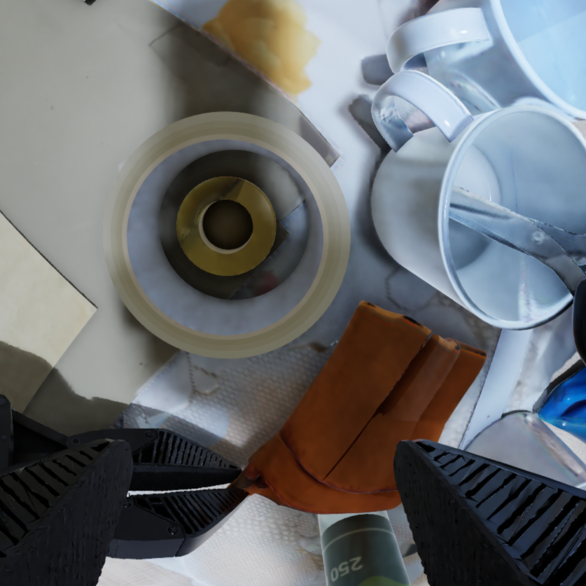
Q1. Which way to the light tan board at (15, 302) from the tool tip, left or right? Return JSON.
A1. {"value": "left"}

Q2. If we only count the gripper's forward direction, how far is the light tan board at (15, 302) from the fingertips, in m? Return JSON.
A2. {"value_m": 0.116}

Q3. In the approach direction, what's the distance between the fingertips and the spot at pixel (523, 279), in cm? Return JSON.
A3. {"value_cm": 6.8}

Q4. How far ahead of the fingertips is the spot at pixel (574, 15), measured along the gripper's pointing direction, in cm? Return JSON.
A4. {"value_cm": 6.2}

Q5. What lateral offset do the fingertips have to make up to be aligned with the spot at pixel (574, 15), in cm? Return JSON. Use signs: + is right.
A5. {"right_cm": 14.5}

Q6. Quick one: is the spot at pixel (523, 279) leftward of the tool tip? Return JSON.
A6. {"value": false}

